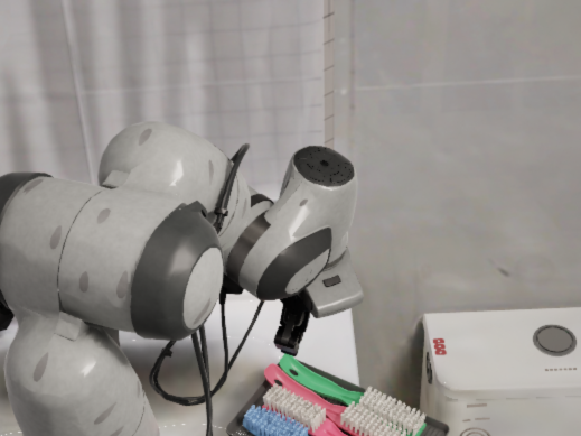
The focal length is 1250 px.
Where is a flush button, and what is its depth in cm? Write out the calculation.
Location: (554, 341)
Edge pixels: (538, 336), (571, 343)
Size in the image = √((571 − 538)² + (343 − 336)²) = 34 px
Actual size ≈ 5.0 cm
Depth = focal length × actual size / size in the image = 1250 × 5.0 / 34 = 183.8 cm
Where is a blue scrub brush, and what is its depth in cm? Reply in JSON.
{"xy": [258, 424], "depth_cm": 172.1}
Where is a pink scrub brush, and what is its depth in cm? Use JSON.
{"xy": [306, 417], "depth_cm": 171.5}
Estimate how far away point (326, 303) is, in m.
1.44
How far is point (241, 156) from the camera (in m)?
1.11
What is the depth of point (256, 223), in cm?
135.3
